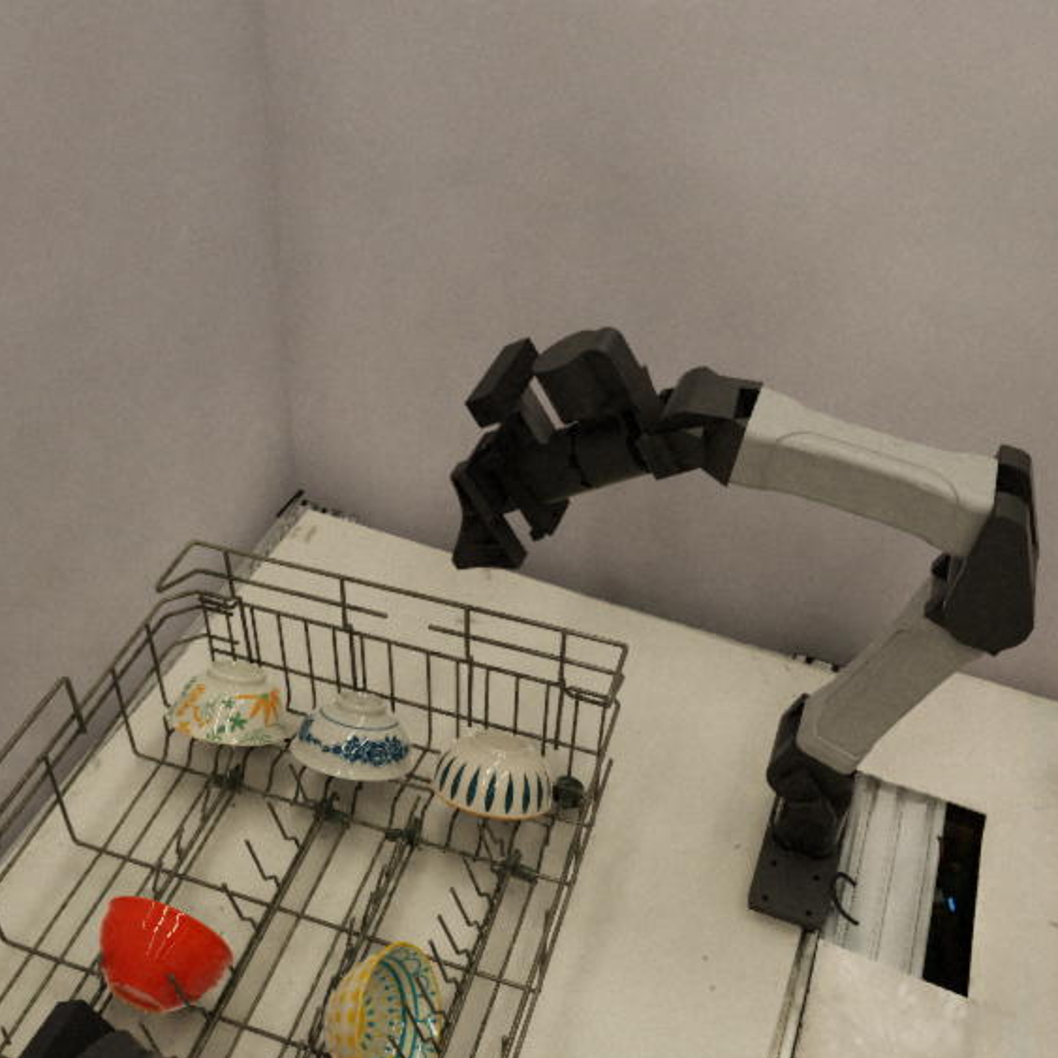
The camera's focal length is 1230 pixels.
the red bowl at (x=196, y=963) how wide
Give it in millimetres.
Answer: 101
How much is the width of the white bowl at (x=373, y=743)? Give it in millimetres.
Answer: 109
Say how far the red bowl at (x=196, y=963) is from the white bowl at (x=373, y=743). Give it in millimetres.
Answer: 253
